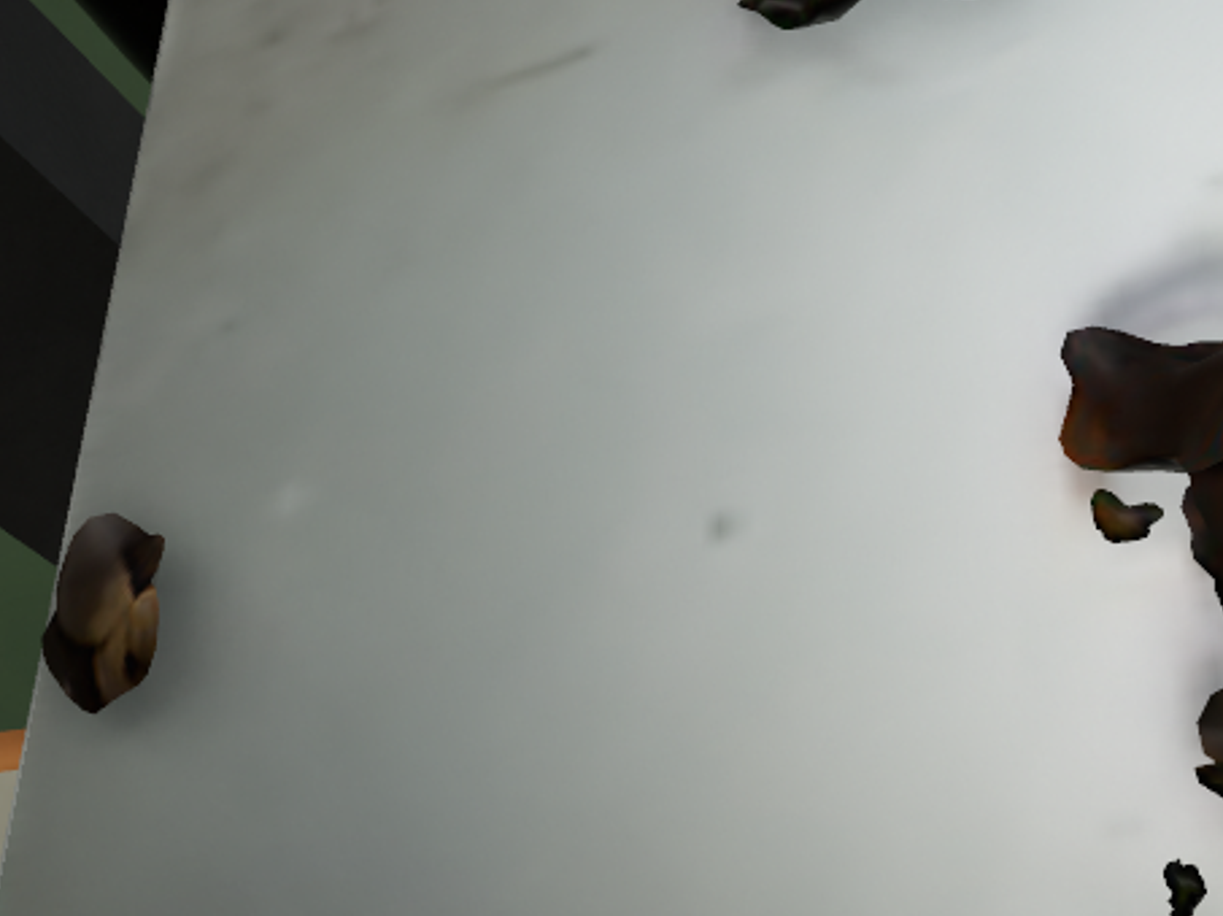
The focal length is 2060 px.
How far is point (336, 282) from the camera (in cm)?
39.5
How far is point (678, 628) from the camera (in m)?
0.325
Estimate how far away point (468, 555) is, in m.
0.349
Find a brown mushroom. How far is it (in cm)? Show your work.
Pixel: (98, 568)
Endpoints: (80, 707), (132, 523)
Size in pixels = sqrt((132 - 80)**2 + (707 - 523)**2) = 191 px
Physical size ~ 3.5 cm
Depth = focal length * physical size / size in pixels = 2060 * 3.5 / 191 = 37.7 cm
